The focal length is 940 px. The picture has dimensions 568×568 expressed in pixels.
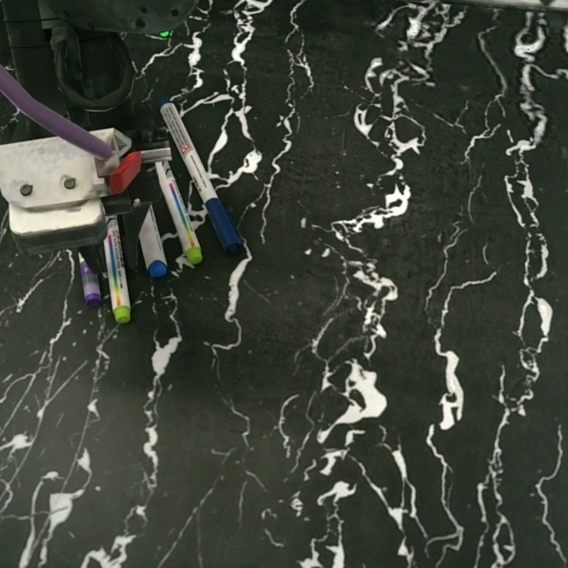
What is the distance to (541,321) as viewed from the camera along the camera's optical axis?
603mm

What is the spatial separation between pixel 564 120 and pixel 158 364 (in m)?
0.349

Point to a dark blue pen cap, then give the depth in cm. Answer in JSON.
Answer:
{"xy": [218, 218], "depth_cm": 63.0}

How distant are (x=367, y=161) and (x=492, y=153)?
0.091 m

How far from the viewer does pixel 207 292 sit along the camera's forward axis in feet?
2.011

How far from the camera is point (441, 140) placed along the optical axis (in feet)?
2.239

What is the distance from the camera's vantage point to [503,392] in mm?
577

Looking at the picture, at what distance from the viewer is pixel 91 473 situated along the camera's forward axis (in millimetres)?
547

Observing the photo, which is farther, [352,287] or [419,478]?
[352,287]

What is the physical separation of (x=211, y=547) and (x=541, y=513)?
188 mm

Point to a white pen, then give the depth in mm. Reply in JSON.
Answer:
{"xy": [113, 245], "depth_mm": 619}

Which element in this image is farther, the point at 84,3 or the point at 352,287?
the point at 352,287

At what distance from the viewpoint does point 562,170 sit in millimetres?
669

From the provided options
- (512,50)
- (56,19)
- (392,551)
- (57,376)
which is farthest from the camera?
(512,50)

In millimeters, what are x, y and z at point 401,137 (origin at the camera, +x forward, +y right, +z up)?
(684, 85, 106)

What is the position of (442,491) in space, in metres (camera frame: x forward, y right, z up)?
(0.543, 0.091, -0.119)

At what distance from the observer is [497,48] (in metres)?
0.732

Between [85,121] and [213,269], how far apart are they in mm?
168

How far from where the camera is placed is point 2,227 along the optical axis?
0.639 m
